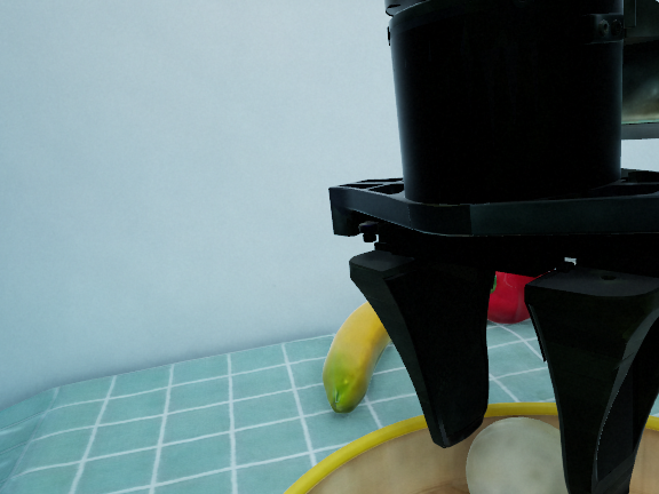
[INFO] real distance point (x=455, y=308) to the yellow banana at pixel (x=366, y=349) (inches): 9.0
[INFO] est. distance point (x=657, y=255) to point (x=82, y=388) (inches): 17.0
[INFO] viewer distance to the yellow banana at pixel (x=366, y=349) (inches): 15.9
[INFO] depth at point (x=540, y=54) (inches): 4.7
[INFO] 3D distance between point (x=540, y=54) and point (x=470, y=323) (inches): 3.8
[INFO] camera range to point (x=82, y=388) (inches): 17.2
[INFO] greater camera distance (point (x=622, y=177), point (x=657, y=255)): point (x=622, y=177)
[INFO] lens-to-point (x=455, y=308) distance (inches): 7.1
